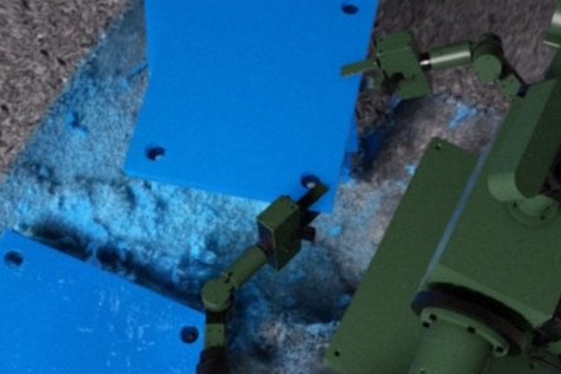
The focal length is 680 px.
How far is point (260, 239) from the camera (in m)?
1.271
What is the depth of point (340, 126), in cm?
135.2
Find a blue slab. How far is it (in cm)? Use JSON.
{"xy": [229, 112], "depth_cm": 135.6}
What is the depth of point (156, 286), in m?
1.497
